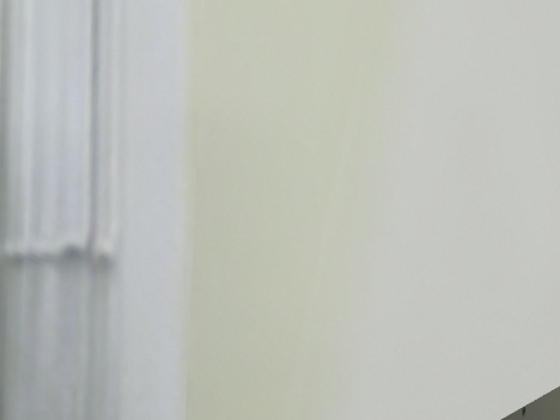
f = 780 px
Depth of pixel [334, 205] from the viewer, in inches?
4.0 inches.

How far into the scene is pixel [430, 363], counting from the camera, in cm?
12.5 centimetres.

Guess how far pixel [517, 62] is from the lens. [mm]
142 millimetres.

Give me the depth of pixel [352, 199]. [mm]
105 millimetres.

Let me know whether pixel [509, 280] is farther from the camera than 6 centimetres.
Yes.

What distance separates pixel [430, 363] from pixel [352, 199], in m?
0.035 metres.

